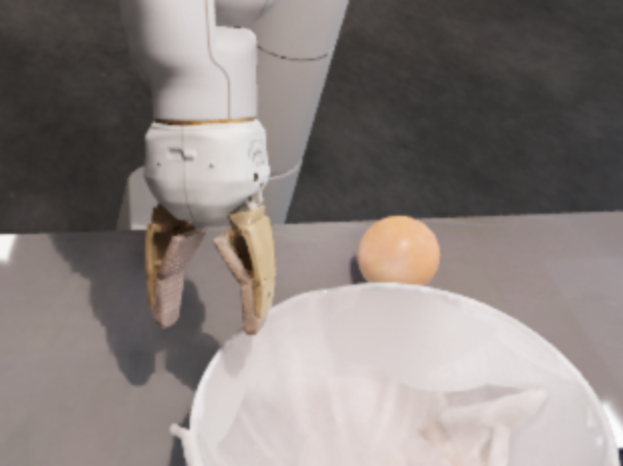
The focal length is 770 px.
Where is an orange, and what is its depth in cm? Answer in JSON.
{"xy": [380, 259], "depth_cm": 80.0}
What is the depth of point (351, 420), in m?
0.706
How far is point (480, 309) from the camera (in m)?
0.668
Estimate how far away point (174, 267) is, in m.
0.627
